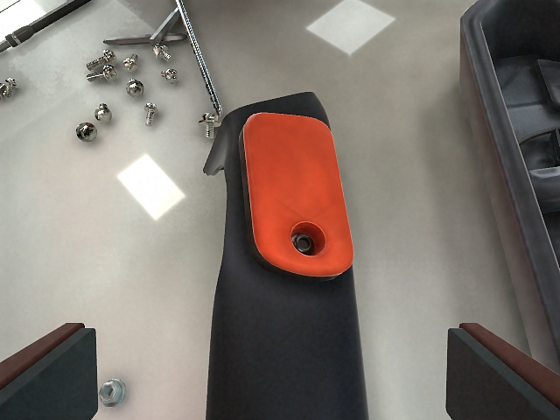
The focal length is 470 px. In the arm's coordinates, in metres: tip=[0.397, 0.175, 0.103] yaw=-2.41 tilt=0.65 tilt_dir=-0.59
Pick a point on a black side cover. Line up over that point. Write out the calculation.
Black side cover: at (293, 324)
Where the gripper would land: (302, 386)
Offset right in the picture ≈ -0.003 m
Offset up in the picture ≈ 0.021 m
Picture right, in the arm's axes = (cos(yaw), sin(yaw)) = (cos(-2.41), sin(-2.41)) = (-0.744, -0.668)
Picture up, in the arm's axes = (-sin(yaw), cos(yaw)) = (0.668, -0.744)
Move = offset right × picture right + offset up × picture up = -0.003 × (-0.744, -0.668) + 0.021 × (0.668, -0.744) = (0.016, -0.014) m
New position = tip + move = (0.397, 0.175) + (0.016, -0.014) = (0.413, 0.161) m
Distance to move = √(0.016² + (-0.014)²) = 0.021 m
Lined up already (within 0.02 m)? 0.021 ≥ 0.02, so no
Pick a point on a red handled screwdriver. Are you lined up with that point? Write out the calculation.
Red handled screwdriver: at (208, 79)
Where the gripper would land: (302, 386)
Offset right in the picture ≈ -0.064 m
Offset up in the picture ≈ 0.207 m
Picture right, in the arm's axes = (cos(yaw), sin(yaw)) = (cos(-2.41), sin(-2.41)) = (-0.744, -0.668)
Picture up, in the arm's axes = (-sin(yaw), cos(yaw)) = (0.668, -0.744)
Move = offset right × picture right + offset up × picture up = -0.064 × (-0.744, -0.668) + 0.207 × (0.668, -0.744) = (0.186, -0.111) m
New position = tip + move = (0.397, 0.175) + (0.186, -0.111) = (0.583, 0.064) m
Distance to move = √(0.186² + (-0.111)²) = 0.217 m
Lined up (within 0.02 m)? 0.217 ≥ 0.02, so no
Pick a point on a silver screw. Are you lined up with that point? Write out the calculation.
Silver screw: at (91, 132)
Where the gripper would land: (302, 386)
Offset right in the picture ≈ -0.148 m
Offset up in the picture ≈ 0.180 m
Picture right, in the arm's axes = (cos(yaw), sin(yaw)) = (cos(-2.41), sin(-2.41)) = (-0.744, -0.668)
Picture up, in the arm's axes = (-sin(yaw), cos(yaw)) = (0.668, -0.744)
Move = offset right × picture right + offset up × picture up = -0.148 × (-0.744, -0.668) + 0.180 × (0.668, -0.744) = (0.230, -0.035) m
New position = tip + move = (0.397, 0.175) + (0.230, -0.035) = (0.627, 0.140) m
Distance to move = √(0.230² + (-0.035)²) = 0.233 m
Lined up (within 0.02 m)? 0.233 ≥ 0.02, so no
